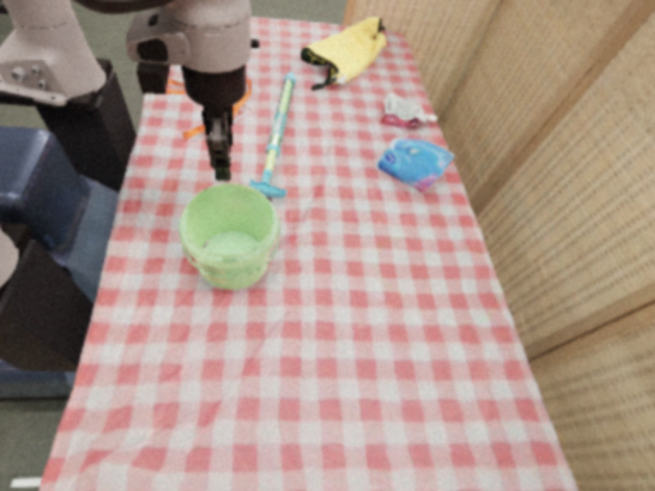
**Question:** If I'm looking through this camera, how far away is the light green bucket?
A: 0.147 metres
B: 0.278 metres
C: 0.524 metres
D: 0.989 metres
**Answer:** C: 0.524 metres

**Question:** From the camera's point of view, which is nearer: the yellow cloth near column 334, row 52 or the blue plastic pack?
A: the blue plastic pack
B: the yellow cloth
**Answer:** A: the blue plastic pack

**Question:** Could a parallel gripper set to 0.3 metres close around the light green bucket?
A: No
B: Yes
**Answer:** B: Yes

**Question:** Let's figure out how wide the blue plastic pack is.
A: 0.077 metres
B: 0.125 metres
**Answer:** B: 0.125 metres

